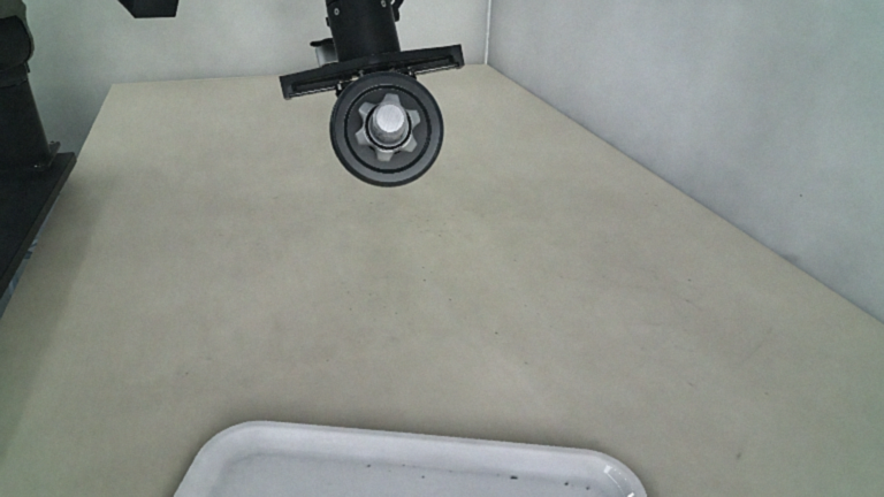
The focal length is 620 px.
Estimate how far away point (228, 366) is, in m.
0.459
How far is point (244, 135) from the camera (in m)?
0.883
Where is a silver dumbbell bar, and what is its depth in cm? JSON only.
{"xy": [393, 123], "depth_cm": 43.8}
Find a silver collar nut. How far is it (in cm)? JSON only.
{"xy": [406, 140], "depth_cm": 48.7}
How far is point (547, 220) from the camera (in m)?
0.671
